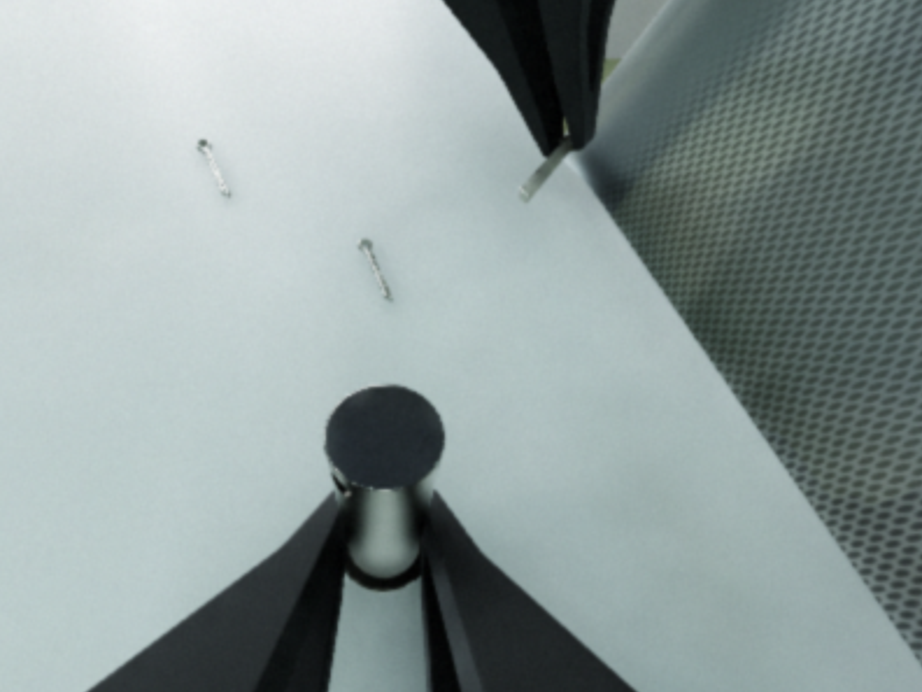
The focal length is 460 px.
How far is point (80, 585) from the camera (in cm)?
12.8
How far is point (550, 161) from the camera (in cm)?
14.3
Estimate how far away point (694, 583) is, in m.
0.137
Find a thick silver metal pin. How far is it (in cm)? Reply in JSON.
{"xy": [378, 476], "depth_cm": 6.6}
